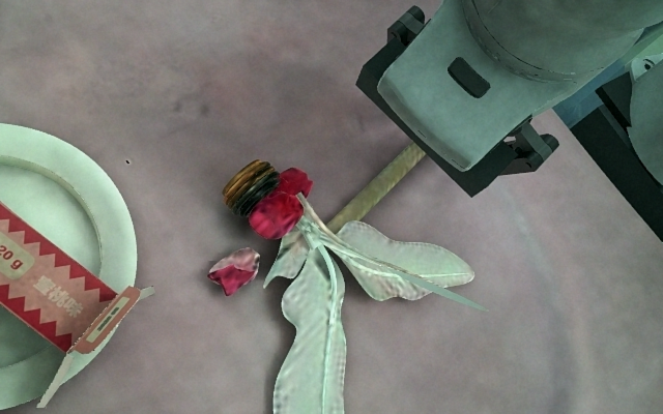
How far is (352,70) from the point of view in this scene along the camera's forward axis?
0.540 metres

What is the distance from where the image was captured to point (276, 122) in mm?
497

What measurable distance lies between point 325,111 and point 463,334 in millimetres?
202

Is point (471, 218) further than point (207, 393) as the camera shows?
Yes

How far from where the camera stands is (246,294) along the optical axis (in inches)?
17.22

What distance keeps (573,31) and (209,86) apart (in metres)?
0.296

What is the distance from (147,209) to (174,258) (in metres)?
0.039

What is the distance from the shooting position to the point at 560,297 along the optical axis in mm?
515

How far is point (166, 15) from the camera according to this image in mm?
505

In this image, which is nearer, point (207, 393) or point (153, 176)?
point (207, 393)

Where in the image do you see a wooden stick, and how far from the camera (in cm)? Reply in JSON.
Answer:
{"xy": [412, 155], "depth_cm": 51.2}

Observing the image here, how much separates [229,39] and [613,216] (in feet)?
1.184

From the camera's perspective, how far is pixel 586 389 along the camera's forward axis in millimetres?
490

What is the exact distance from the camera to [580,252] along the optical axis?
539 millimetres

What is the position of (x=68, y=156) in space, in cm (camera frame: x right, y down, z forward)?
(-17.1, -3.3, 42.1)

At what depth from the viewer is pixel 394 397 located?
441mm

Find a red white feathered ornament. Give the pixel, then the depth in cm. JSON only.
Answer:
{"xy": [367, 248], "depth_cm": 46.4}

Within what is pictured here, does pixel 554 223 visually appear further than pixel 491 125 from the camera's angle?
Yes

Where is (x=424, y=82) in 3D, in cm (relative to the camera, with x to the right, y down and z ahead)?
(4.5, -6.0, 31.1)
